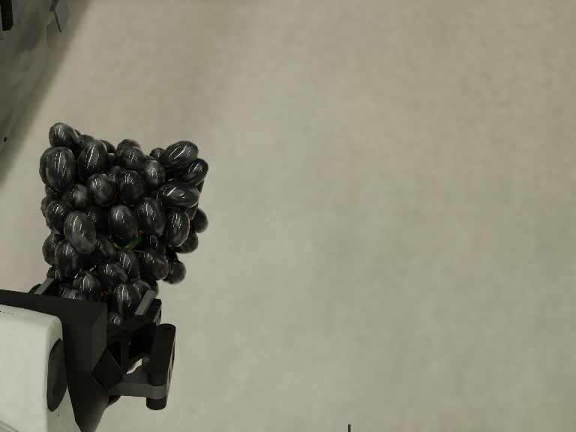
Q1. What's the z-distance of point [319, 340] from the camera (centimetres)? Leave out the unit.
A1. 157

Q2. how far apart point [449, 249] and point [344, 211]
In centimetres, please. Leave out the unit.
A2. 20

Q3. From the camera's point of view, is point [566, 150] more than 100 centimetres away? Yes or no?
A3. yes

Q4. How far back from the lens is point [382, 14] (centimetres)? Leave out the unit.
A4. 182

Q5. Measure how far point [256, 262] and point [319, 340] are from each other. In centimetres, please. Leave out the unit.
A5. 18

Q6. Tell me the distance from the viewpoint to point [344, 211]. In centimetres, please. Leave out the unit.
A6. 166

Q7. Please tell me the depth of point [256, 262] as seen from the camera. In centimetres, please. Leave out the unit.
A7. 161

